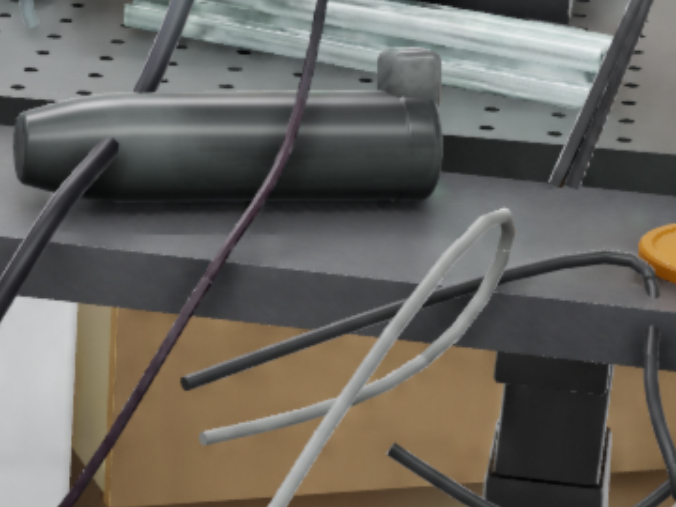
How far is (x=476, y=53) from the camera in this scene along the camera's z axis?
143.3cm

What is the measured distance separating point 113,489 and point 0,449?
211mm

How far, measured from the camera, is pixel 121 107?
1.291 metres

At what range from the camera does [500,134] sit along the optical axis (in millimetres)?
1379

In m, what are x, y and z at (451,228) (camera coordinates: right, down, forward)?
(0.040, -0.009, 1.314)

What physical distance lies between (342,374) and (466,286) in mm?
1766

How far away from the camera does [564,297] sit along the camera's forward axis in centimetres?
124.8

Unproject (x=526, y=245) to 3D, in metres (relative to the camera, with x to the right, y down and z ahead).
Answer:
(0.066, -0.003, 1.302)

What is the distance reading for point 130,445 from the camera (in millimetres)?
2967

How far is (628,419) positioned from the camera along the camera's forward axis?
3105 millimetres

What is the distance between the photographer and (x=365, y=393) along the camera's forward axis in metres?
1.199

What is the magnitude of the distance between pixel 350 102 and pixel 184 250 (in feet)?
0.302

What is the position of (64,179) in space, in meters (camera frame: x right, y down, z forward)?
(-0.095, -0.026, 1.288)

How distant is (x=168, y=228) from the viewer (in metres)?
1.287

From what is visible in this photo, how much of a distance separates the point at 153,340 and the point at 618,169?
1595mm

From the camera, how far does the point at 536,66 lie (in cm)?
142.4
